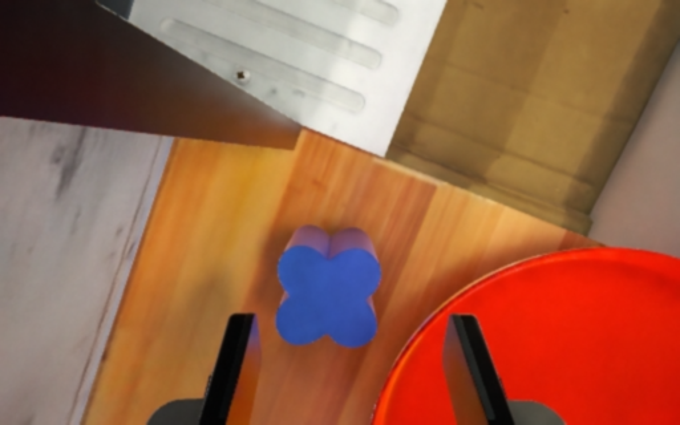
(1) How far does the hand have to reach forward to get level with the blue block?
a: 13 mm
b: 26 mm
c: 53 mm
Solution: a
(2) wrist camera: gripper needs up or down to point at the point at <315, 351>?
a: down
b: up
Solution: a
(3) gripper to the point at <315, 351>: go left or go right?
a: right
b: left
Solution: b
